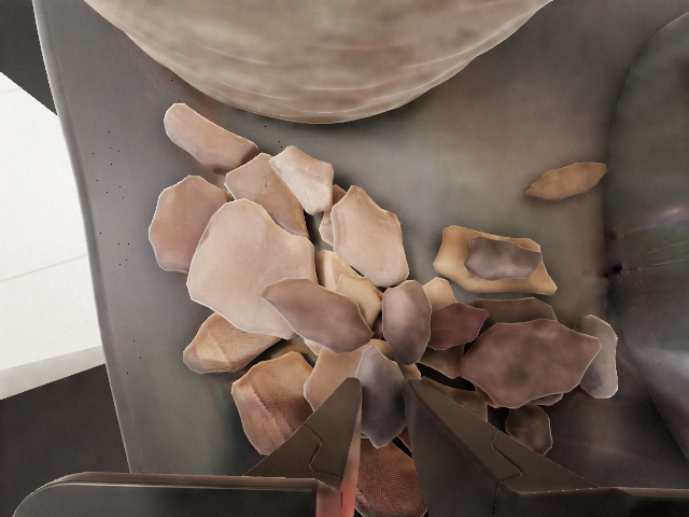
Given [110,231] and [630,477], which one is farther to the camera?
[630,477]

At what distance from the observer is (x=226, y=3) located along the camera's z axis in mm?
69

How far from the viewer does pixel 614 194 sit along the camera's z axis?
0.552 ft

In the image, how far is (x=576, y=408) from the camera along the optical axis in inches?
6.31

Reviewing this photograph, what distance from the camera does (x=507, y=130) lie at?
0.563 feet

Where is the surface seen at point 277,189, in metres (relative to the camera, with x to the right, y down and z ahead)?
(-0.027, -0.027, 0.135)

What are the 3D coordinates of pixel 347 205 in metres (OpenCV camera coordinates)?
(0.001, -0.020, 0.126)

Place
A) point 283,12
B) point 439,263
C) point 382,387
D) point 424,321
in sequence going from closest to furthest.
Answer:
point 283,12
point 382,387
point 424,321
point 439,263

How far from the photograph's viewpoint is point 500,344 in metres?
0.130

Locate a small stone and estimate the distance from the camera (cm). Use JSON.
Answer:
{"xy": [380, 400], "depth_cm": 9.9}

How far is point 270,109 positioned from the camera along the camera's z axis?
0.132m

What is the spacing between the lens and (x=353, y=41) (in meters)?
0.077

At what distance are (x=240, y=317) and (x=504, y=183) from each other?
5.39 inches

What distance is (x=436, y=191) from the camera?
162 mm

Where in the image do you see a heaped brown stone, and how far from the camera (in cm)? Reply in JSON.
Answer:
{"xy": [381, 262], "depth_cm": 12.5}

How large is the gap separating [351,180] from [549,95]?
0.116 metres

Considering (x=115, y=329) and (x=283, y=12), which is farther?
(x=115, y=329)

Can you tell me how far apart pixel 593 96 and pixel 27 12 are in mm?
464

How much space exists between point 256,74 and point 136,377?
11.9 centimetres
